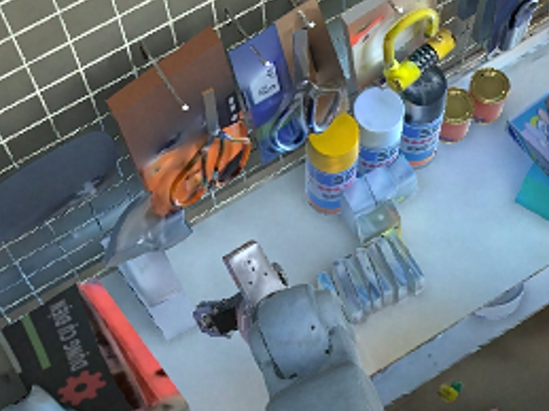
The estimated distance from the spot at (369,255) to the black red box at (132,395) is 0.40 m.
Between the black red box at (132,395) and the spot at (369,255), the one that comes first in depth is the black red box at (132,395).
Ranking the spot at (541,202) and the spot at (501,5) by depth, the farther comes out as the spot at (541,202).
The depth of the spot at (140,280) is 1.52 m.
In the real scene, the spot at (28,380) and the spot at (501,5) are separated by 0.65 m, point to point.
Relative to the camera, the spot at (28,380) sits at a depth of 1.36 m.
Relative to the camera, the spot at (285,22) sits at a depth of 1.30 m.
The distance from the camera to the spot at (54,179) is 1.30 m.
